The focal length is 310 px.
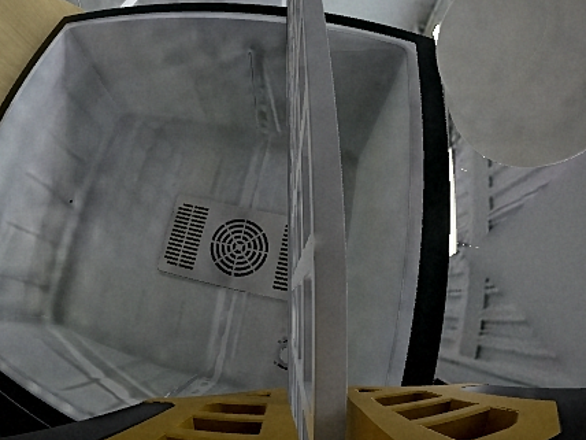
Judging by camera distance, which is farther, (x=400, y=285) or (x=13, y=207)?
(x=13, y=207)

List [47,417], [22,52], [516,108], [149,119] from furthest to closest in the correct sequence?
[149,119], [22,52], [47,417], [516,108]

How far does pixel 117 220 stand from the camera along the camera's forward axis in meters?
0.40

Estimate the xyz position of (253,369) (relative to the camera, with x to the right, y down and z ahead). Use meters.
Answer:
(-0.048, 0.190, 0.356)

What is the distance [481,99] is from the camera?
11.3cm

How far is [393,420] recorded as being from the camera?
0.110 feet

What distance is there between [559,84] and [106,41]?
1.380ft

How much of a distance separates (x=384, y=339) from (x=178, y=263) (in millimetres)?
291

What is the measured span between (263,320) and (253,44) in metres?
0.32

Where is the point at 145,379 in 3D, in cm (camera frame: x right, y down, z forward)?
(-15.3, 16.8, 26.6)

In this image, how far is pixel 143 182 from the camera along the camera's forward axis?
1.363 feet

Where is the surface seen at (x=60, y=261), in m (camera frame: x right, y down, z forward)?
(-0.330, 0.061, 0.346)

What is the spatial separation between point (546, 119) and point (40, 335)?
1.493 ft

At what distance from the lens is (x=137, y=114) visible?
432mm

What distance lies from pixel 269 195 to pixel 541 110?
1.202 feet

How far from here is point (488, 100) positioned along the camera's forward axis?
4.25 inches

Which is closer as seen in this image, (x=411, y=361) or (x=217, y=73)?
(x=411, y=361)

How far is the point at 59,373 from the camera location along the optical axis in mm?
187

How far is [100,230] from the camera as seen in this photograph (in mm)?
389

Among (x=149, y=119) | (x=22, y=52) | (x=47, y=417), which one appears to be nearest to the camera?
(x=47, y=417)

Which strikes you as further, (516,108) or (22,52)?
(22,52)

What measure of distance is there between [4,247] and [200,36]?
32.8cm

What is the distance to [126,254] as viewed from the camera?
1.258 ft
